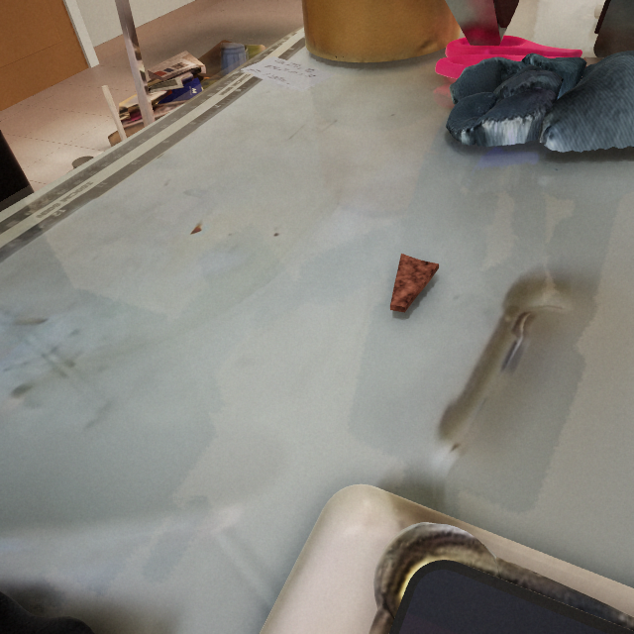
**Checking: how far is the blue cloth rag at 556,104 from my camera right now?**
22.4 centimeters

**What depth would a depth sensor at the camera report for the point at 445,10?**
32.2 centimeters

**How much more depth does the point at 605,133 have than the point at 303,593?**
11.8 centimeters

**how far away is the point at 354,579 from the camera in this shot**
10.0 centimeters

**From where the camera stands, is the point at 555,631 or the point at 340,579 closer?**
the point at 555,631

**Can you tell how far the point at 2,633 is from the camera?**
9.5 centimeters

